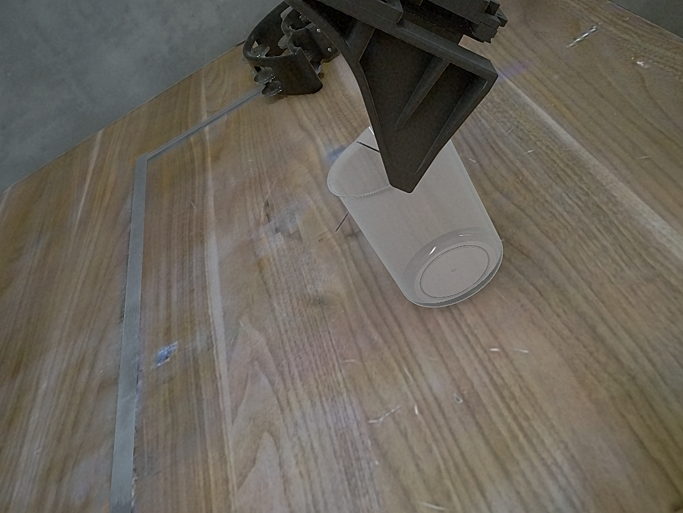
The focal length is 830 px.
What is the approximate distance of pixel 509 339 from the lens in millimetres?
451

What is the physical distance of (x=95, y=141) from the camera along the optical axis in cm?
116.1

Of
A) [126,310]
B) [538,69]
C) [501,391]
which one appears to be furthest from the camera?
[126,310]

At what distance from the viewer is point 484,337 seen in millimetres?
462

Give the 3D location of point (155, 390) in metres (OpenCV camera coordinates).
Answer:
(-0.133, 0.095, 0.592)

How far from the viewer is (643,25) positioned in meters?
0.63

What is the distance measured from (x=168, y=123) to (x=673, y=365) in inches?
31.34

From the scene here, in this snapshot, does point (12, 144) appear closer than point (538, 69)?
No

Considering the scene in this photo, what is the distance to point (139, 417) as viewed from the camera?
0.58 meters

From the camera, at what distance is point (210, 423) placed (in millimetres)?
529

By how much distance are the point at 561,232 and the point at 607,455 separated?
0.17 metres

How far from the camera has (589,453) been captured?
371 mm

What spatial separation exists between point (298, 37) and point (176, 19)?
308 mm

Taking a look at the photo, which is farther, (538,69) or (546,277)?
(538,69)

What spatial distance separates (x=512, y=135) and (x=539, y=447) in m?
0.29

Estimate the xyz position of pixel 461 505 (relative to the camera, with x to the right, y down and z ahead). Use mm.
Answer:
(55, 115, 385)

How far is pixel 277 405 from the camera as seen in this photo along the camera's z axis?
50.9 centimetres
